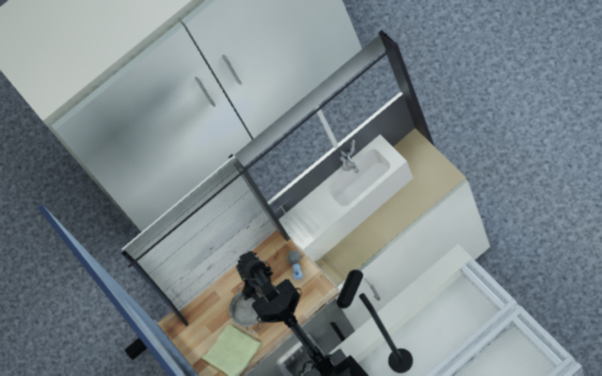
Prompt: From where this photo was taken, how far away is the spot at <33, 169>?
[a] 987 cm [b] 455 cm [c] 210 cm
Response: [b]

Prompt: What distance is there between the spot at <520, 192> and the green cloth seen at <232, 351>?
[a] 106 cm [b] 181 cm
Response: [a]

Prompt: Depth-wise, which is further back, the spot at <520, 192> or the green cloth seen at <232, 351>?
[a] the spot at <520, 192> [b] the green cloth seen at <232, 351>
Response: [a]

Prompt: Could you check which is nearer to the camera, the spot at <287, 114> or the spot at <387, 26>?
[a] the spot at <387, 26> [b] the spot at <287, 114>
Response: [b]

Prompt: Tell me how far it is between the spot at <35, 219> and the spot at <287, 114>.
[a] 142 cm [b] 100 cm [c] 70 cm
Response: [a]

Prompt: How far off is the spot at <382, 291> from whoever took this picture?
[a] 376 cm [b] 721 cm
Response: [a]

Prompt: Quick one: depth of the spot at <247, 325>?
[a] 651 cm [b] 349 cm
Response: [b]

